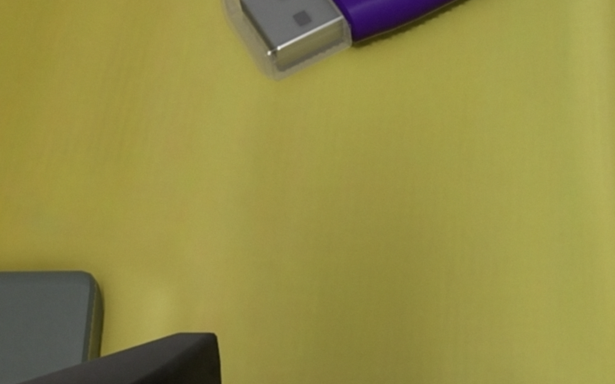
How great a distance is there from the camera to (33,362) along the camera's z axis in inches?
5.34

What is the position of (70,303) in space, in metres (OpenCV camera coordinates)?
(-0.030, 0.014, 0.139)

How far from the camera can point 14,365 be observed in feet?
0.445

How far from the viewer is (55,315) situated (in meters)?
0.139

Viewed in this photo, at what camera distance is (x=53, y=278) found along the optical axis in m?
0.141

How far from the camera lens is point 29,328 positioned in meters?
0.138

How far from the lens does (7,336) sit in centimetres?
13.7

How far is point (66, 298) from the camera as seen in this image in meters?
0.140

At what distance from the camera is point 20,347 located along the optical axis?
13.7 cm

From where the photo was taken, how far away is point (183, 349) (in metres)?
0.060

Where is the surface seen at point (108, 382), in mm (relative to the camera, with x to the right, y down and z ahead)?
(-9, 8, 48)

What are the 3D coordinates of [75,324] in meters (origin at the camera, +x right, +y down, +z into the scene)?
(-0.029, 0.017, 0.138)
